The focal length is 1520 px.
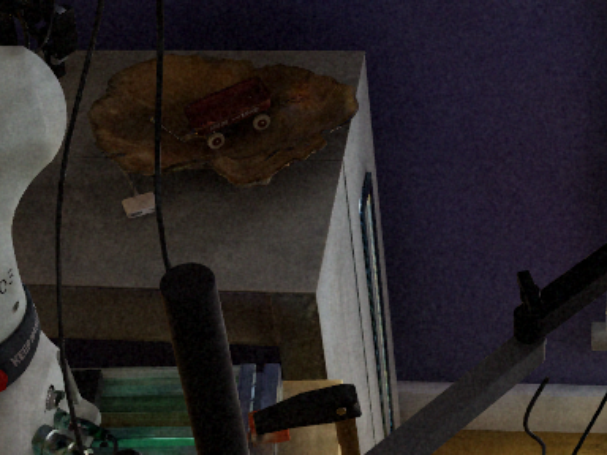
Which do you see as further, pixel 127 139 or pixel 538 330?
pixel 127 139

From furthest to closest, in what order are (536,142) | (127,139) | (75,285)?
(536,142), (127,139), (75,285)

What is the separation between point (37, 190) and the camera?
5.889 ft

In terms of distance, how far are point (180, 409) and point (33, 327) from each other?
0.641ft

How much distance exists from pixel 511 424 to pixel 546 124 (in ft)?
1.935

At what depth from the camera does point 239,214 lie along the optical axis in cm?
172.6

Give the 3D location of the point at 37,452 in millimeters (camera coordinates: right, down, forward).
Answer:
(-227, 192, 1298)

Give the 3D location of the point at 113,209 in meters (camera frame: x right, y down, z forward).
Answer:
(-0.220, -0.021, 1.754)

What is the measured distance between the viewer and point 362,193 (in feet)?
6.360

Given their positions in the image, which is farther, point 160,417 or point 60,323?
point 160,417

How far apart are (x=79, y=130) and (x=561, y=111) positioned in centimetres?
63.6

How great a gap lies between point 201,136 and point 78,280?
0.245 meters

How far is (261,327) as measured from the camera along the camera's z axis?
65.57 inches

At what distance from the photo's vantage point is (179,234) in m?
1.709

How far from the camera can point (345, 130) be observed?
182.2cm

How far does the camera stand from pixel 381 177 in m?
2.133

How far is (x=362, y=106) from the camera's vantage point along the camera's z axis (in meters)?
1.938
